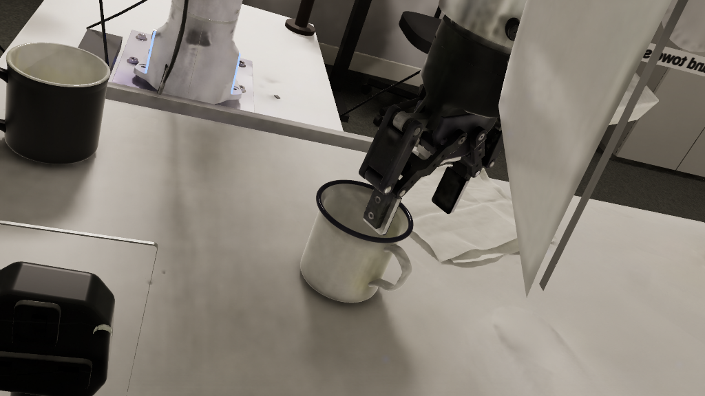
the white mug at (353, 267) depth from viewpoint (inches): 22.8
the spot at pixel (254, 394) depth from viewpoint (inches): 19.1
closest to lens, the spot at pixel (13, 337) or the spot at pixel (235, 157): spot at pixel (13, 337)
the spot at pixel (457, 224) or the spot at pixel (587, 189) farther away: spot at pixel (457, 224)
